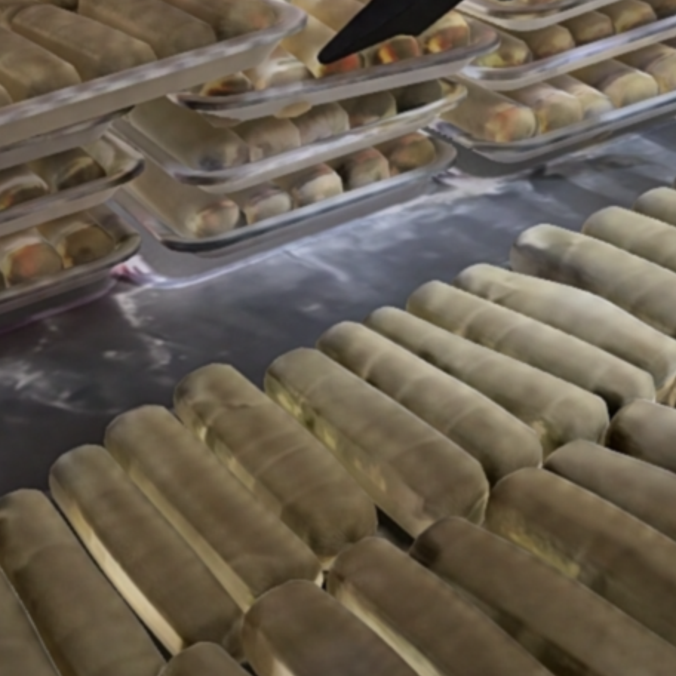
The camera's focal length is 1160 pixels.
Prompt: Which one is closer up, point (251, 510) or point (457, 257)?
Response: point (251, 510)

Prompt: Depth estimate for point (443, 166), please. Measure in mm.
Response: 502 mm

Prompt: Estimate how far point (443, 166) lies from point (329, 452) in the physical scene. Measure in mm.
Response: 201 mm

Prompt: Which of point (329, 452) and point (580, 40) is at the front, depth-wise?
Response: point (329, 452)

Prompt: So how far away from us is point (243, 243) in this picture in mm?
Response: 477 mm

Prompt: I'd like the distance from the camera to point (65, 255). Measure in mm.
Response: 460 mm

